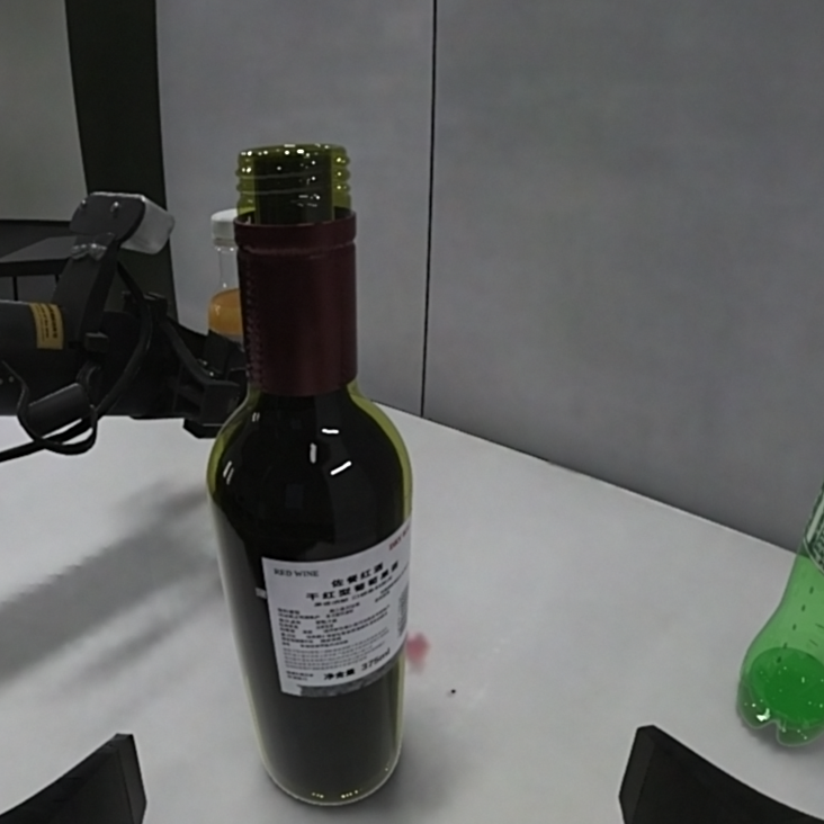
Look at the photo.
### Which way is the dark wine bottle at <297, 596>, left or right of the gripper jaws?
left

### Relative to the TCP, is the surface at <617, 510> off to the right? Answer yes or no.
yes

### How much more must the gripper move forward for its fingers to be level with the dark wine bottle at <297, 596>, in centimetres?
5.7 cm

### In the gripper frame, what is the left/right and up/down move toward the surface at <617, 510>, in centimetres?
right: 16.7 cm, down: 2.5 cm

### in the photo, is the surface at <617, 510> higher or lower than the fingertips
higher

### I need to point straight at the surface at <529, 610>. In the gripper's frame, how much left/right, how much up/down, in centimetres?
right: 8.5 cm, down: 5.8 cm

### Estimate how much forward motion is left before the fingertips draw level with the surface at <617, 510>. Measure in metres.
0.296 m

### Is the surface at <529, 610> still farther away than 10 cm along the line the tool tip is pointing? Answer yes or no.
yes

